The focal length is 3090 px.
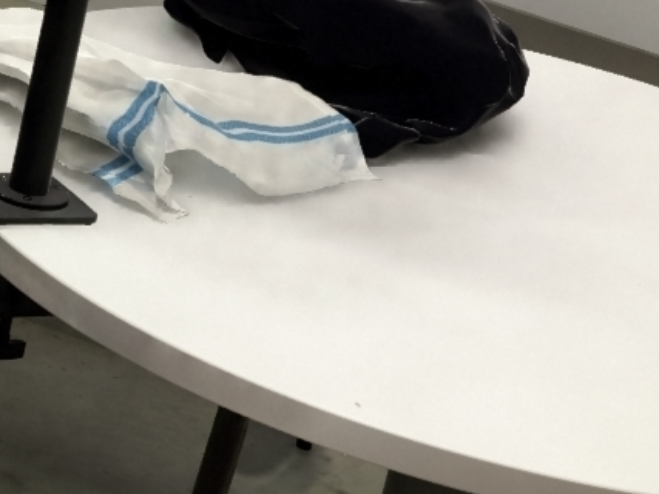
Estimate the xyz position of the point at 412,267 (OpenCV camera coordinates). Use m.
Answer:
(0.058, 0.014, 2.142)

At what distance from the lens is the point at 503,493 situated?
1.88m

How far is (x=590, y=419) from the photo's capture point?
1.96 m

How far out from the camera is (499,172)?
2380 millimetres

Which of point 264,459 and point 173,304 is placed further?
point 264,459

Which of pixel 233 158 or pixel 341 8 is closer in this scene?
pixel 233 158

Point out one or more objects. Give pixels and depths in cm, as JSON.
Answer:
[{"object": "white towel", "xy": [168, 110], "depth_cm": 216.3}]

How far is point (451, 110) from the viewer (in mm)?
2387

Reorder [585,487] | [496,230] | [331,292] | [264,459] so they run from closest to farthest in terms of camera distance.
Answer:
[585,487]
[331,292]
[496,230]
[264,459]

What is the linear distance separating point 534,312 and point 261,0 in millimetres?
430

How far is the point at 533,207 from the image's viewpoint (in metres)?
2.32

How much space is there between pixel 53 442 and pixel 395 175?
1175 mm

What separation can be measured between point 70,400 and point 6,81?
1285 millimetres

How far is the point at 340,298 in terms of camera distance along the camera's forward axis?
205.6 cm

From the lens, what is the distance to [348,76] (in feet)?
7.96

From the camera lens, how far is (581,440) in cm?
192.7

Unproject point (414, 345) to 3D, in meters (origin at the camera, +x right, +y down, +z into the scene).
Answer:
(0.055, 0.064, 2.011)

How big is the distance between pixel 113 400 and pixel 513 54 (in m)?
1.21
